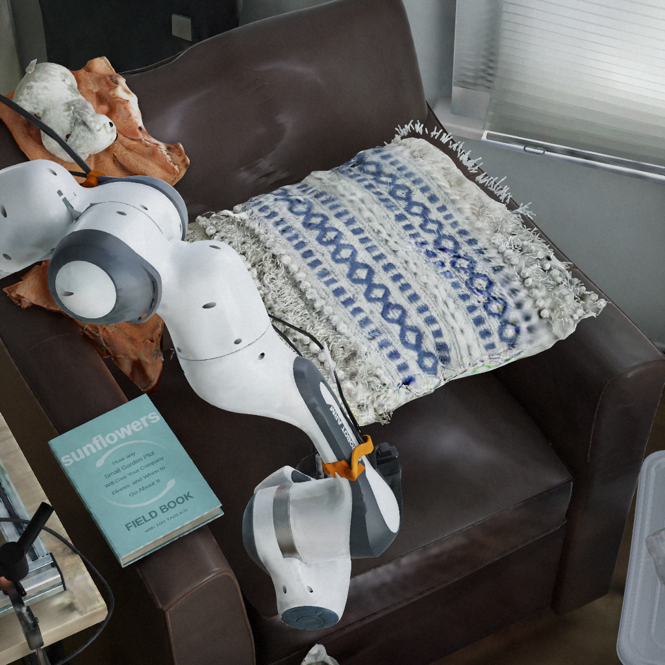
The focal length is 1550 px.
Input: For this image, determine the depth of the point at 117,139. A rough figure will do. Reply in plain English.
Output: About 242cm from the camera.
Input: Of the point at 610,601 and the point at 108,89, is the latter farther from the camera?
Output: no
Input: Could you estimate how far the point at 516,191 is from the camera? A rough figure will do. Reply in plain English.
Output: Its depth is about 306cm.
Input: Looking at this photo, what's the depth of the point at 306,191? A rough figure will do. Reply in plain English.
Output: I'd estimate 234cm.
